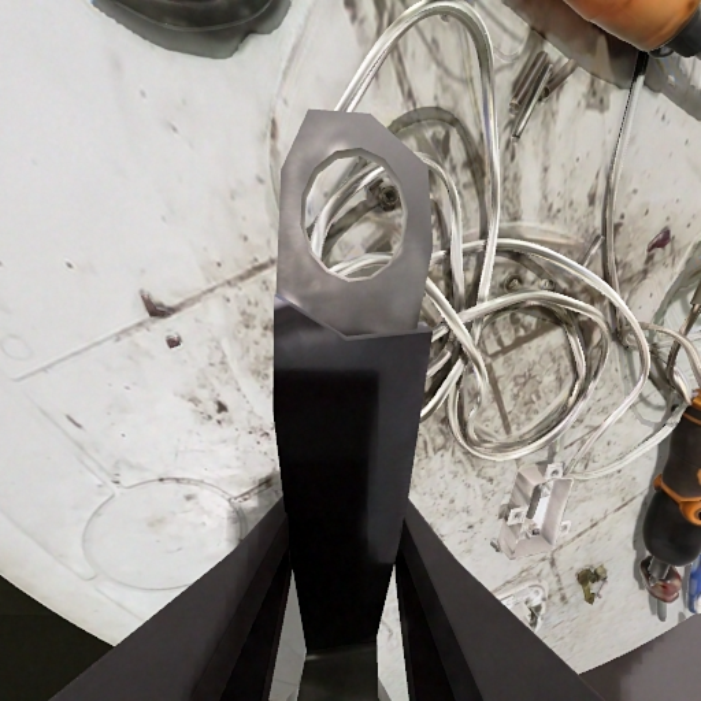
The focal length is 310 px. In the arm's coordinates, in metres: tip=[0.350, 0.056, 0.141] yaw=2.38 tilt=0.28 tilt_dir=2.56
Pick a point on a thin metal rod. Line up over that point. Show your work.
Thin metal rod: at (572, 65)
Where the gripper would land: (308, 392)
Error right in the image ≈ 0.134 m
Error up in the image ≈ 0.174 m
Image right, in the arm's axes = (cos(yaw), sin(yaw)) = (cos(2.38), sin(2.38)) = (-0.724, 0.690)
Image up, in the arm's axes = (-sin(yaw), cos(yaw)) = (-0.690, -0.724)
Move = error right × image right + error up × image up = 0.134 × (-0.724, 0.690) + 0.174 × (-0.690, -0.724) = (-0.217, -0.034) m
Target = tip + move = (0.350, 0.056) + (-0.217, -0.034) = (0.133, 0.022) m
Length of the move = √((-0.217)² + (-0.034)²) = 0.220 m
Lined up before the move (within 0.02 m)? 0.220 ≥ 0.02, so no
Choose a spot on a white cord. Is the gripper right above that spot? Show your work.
White cord: at (685, 341)
Where the gripper would land: (308, 392)
Error right in the image ≈ 0.223 m
Error up in the image ≈ 0.034 m
Image right, in the arm's axes = (cos(yaw), sin(yaw)) = (cos(2.38), sin(2.38)) = (-0.724, 0.690)
Image up, in the arm's axes = (-sin(yaw), cos(yaw)) = (-0.690, -0.724)
Move = error right × image right + error up × image up = 0.223 × (-0.724, 0.690) + 0.034 × (-0.690, -0.724) = (-0.185, 0.129) m
Target = tip + move = (0.350, 0.056) + (-0.185, 0.129) = (0.165, 0.185) m
Length of the move = √((-0.185)² + 0.129²) = 0.226 m
Lined up (within 0.02 m)? 0.226 ≥ 0.02, so no
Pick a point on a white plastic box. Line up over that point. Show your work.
White plastic box: at (546, 530)
Where the gripper would land: (308, 392)
Error right in the image ≈ 0.201 m
Error up in the image ≈ -0.141 m
Image right, in the arm's axes = (cos(yaw), sin(yaw)) = (cos(2.38), sin(2.38)) = (-0.724, 0.690)
Image up, in the arm's axes = (-sin(yaw), cos(yaw)) = (-0.690, -0.724)
Move = error right × image right + error up × image up = 0.201 × (-0.724, 0.690) + (-0.141) × (-0.690, -0.724) = (-0.048, 0.241) m
Target = tip + move = (0.350, 0.056) + (-0.048, 0.241) = (0.302, 0.297) m
Length of the move = √((-0.048)² + 0.241²) = 0.246 m
Lined up before the move (within 0.02 m)? 0.246 ≥ 0.02, so no
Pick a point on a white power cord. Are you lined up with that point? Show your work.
White power cord: at (401, 26)
Where the gripper would land: (308, 392)
Error right in the image ≈ 0.024 m
Error up in the image ≈ 0.149 m
Image right, in the arm's axes = (cos(yaw), sin(yaw)) = (cos(2.38), sin(2.38)) = (-0.724, 0.690)
Image up, in the arm's axes = (-sin(yaw), cos(yaw)) = (-0.690, -0.724)
Move = error right × image right + error up × image up = 0.024 × (-0.724, 0.690) + 0.149 × (-0.690, -0.724) = (-0.120, -0.091) m
Target = tip + move = (0.350, 0.056) + (-0.120, -0.091) = (0.230, -0.035) m
Length of the move = √((-0.120)² + (-0.091)²) = 0.151 m
Lined up (within 0.02 m)? 0.151 ≥ 0.02, so no
